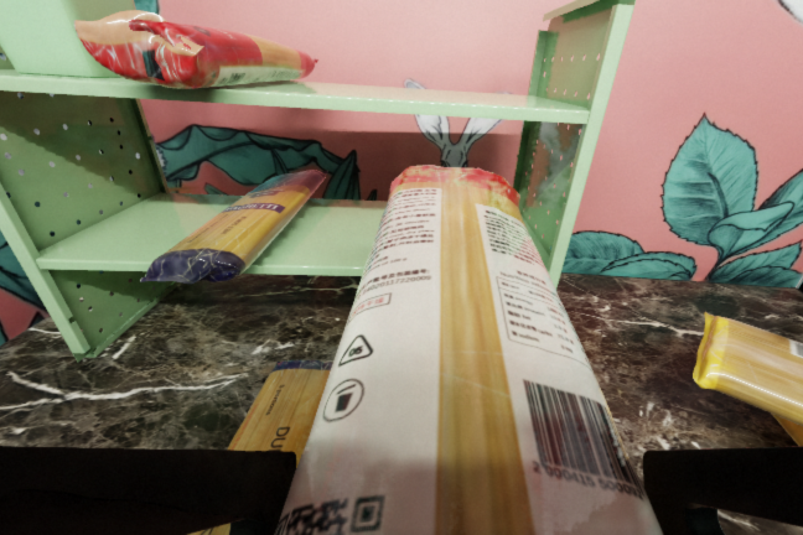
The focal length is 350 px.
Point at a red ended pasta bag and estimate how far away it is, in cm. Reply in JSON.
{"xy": [208, 52], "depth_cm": 23.4}
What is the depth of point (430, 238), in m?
0.13
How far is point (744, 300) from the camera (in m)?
0.57
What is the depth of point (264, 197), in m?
0.40
